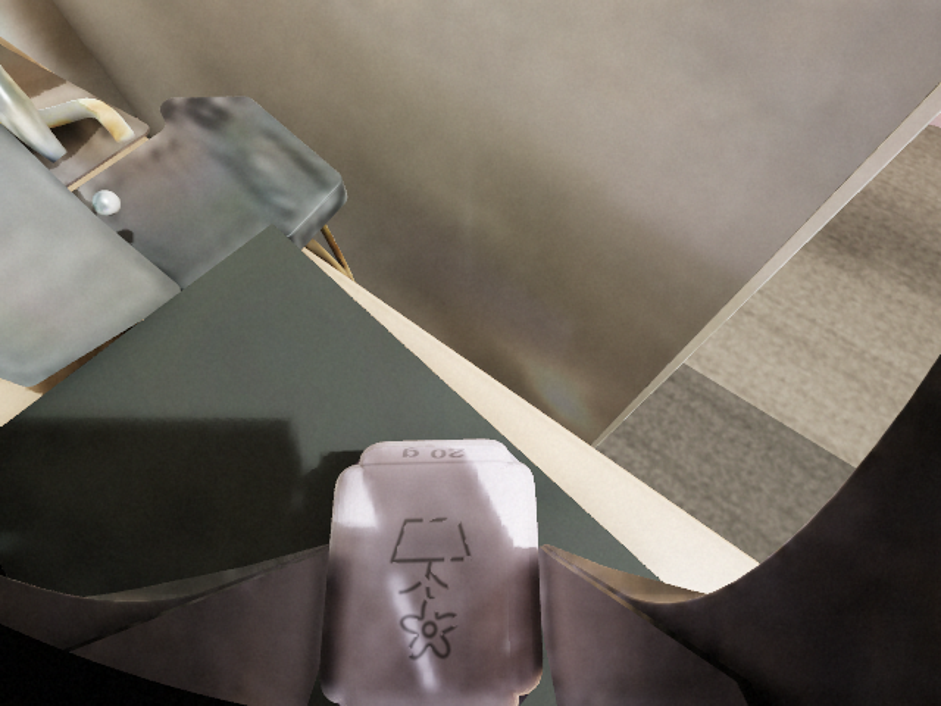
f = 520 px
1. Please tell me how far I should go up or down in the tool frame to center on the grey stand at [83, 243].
2.0 in up
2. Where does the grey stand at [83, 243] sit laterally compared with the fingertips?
5.1 in to the left
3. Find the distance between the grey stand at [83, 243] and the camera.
~7.2 in
